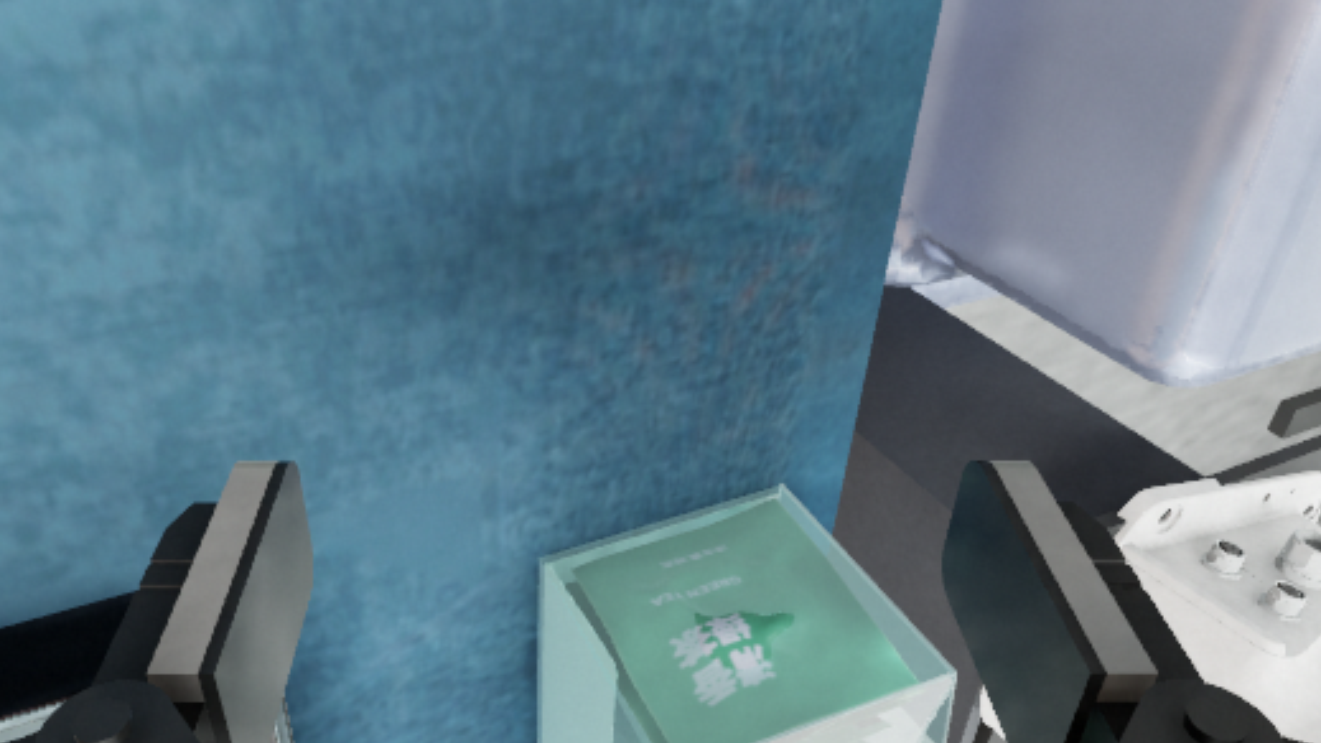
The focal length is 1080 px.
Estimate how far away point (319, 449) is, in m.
0.294
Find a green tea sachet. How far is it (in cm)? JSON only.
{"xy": [752, 647], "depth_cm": 31.9}
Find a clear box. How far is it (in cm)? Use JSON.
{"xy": [627, 703], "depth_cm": 30.1}
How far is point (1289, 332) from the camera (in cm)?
45.0
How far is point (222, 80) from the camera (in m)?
0.234
